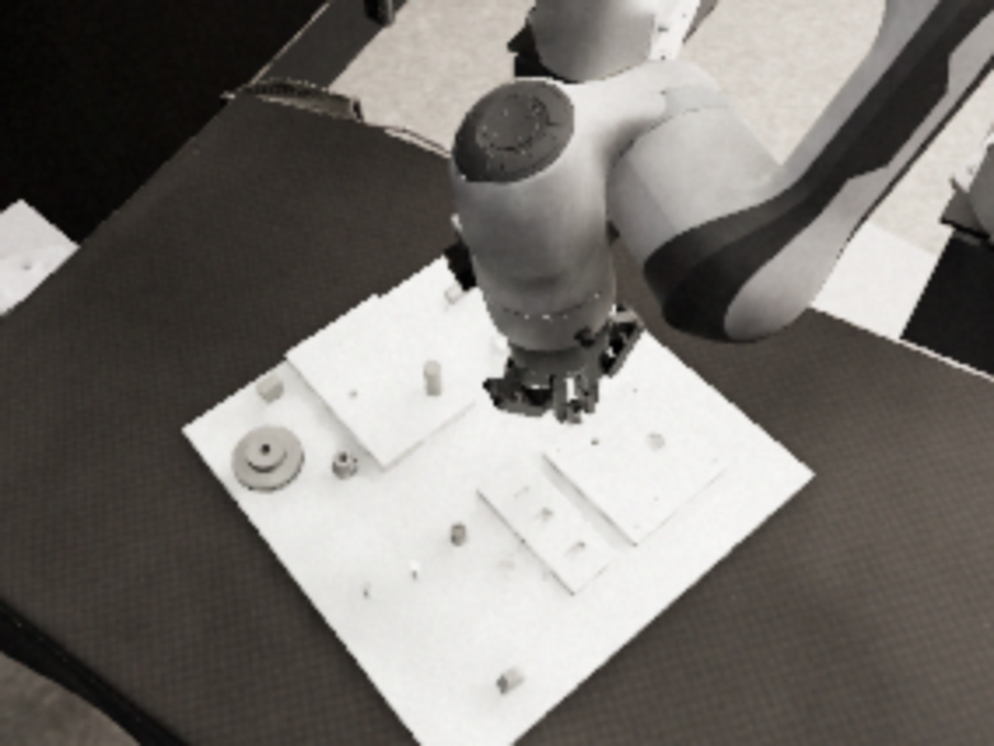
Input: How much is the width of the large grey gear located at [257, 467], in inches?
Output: 2.5
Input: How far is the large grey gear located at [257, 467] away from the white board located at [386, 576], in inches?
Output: 5.7
